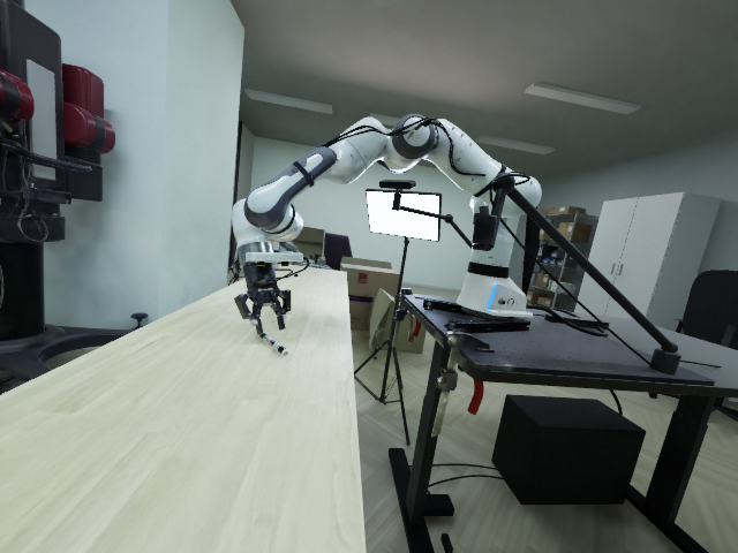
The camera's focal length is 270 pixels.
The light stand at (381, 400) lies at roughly 158 cm from the camera.
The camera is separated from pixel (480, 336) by 72 cm.
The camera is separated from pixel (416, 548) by 87 cm.
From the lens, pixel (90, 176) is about 143 cm away.
